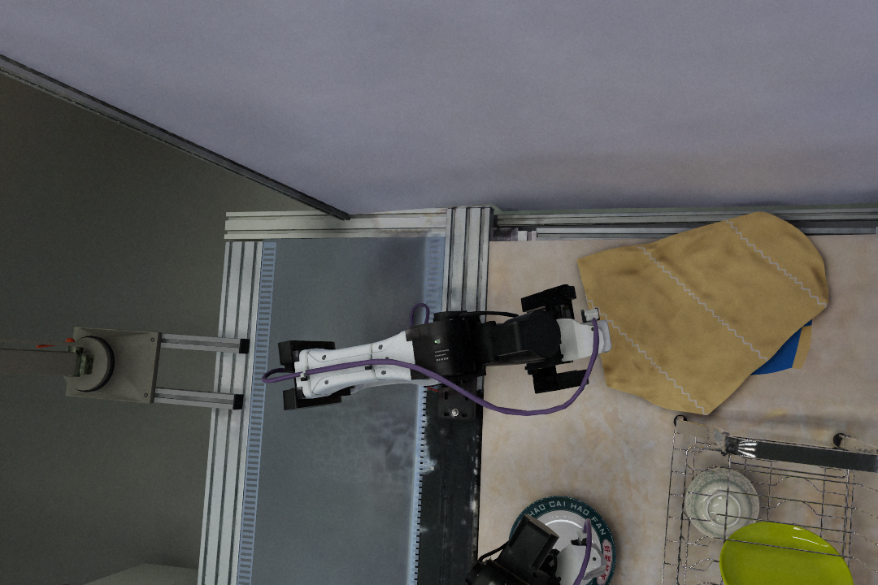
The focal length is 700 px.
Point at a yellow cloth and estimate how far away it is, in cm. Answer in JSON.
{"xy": [722, 279], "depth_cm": 123.8}
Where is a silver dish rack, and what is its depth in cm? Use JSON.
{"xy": [854, 457], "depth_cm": 79.1}
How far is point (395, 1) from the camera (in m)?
0.630
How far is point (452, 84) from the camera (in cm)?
81.1
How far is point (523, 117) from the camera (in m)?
0.908
